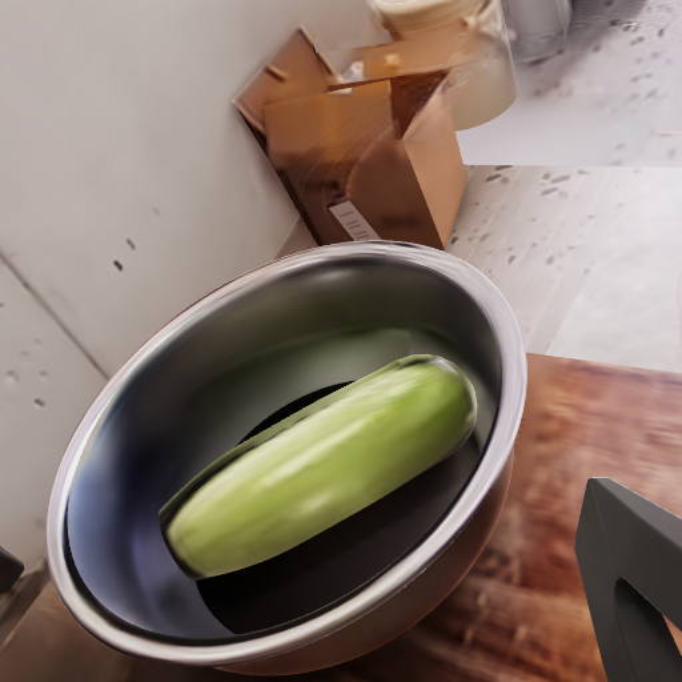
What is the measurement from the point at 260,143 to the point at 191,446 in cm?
132.4

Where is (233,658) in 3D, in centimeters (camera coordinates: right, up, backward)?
(-4.3, -12.7, -31.7)

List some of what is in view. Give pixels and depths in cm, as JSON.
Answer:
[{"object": "brown cardboard box", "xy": [353, 117], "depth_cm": 163.4}, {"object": "whole green gourd", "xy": [295, 473], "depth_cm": 41.0}]

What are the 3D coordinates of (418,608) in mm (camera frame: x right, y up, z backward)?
(35, -119, -353)

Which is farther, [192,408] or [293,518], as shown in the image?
[192,408]

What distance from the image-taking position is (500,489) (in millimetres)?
373

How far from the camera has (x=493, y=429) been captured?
346 mm

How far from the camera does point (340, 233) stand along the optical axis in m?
1.86

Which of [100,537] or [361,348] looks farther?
[361,348]

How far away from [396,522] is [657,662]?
1.111 ft

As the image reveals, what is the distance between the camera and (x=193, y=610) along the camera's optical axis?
0.44 m

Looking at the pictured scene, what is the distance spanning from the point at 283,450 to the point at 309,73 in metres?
1.57

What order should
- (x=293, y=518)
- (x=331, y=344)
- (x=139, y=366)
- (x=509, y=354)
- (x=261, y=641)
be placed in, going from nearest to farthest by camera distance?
(x=261, y=641) < (x=509, y=354) < (x=293, y=518) < (x=139, y=366) < (x=331, y=344)

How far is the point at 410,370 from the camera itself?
42.4 centimetres

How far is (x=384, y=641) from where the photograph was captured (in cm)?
35.9

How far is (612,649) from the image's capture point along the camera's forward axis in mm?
108

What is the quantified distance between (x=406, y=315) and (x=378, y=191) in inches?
50.48

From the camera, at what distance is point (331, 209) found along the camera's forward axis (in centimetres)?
179.5
